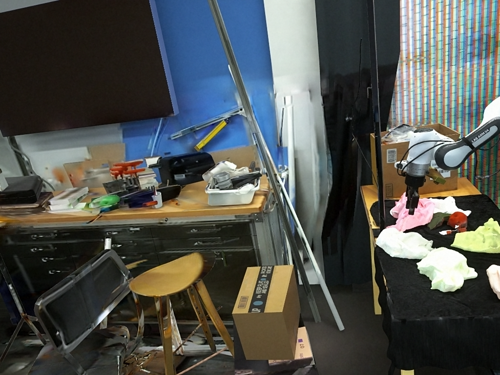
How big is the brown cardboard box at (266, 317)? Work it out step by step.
True size ≈ 40.9 cm
Edge pixels: (266, 265), (266, 359)
Size in pixels = 359 - 265 = 94 px
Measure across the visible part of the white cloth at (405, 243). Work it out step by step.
True size ≈ 11.1 cm
Edge pixels: (403, 257), (408, 232)
Size in pixels = √((408 - 403)² + (257 - 232)²) = 25 px
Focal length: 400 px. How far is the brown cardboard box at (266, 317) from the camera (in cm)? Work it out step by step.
Depth = focal length · true size / size in pixels = 400 · 40.9 / 94 = 174.0 cm
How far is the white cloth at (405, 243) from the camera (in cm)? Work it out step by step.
Depth = focal length · true size / size in pixels = 400 · 11.1 / 25 = 177.6 cm
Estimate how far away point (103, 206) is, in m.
2.459
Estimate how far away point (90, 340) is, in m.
2.113
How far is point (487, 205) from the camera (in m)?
1.966
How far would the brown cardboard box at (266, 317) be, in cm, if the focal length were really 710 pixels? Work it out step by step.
Depth = focal length · true size / size in pixels = 710 · 40.9 / 94 = 308.9 cm
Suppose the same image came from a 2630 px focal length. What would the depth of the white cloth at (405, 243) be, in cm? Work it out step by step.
Depth = focal length · true size / size in pixels = 2630 · 11.1 / 25 = 1167.7 cm
